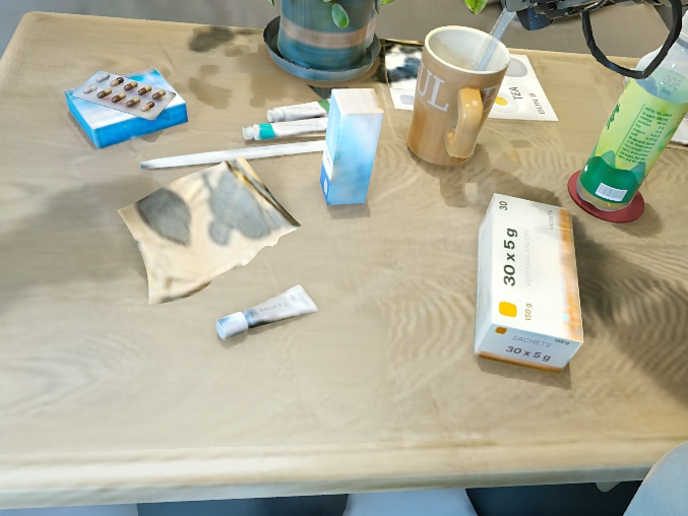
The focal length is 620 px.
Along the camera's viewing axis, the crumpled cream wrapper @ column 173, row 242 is 56.1 cm out.
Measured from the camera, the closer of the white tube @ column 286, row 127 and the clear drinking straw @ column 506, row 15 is the clear drinking straw.
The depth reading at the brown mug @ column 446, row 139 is 65.6 cm.
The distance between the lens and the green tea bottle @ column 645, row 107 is 58.9 cm.
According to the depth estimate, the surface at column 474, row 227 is 65.2 cm from the camera.
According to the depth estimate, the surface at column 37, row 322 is 51.5 cm from the camera.
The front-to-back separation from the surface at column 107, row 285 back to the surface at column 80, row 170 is 9.1 cm.
